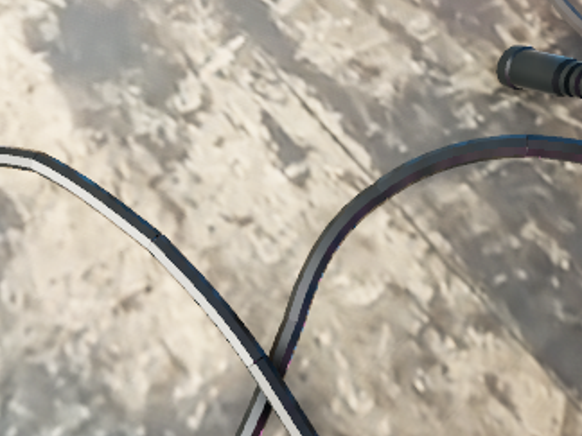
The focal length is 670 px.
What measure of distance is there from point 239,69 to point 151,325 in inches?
5.59

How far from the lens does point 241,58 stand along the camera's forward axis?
0.345 meters

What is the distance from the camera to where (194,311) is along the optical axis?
0.904 ft

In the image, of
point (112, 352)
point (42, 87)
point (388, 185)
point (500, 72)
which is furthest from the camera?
point (500, 72)

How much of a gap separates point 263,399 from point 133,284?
8.8 cm

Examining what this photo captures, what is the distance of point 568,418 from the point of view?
0.273m

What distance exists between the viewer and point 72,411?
9.82 inches

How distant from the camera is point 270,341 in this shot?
273 millimetres

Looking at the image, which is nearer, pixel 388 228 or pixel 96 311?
pixel 96 311

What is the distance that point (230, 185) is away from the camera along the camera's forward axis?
0.307 metres

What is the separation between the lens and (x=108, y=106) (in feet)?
1.051

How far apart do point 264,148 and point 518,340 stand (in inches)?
5.63

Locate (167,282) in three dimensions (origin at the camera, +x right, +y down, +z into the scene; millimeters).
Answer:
(-52, 27, 280)

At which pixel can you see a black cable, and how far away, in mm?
[257, 366], 215 mm

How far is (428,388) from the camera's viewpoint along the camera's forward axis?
0.893 ft

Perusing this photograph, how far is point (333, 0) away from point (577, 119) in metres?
0.143

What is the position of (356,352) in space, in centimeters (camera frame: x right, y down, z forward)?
(2.7, 5.6, 27.6)

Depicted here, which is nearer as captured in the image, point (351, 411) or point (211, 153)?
point (351, 411)
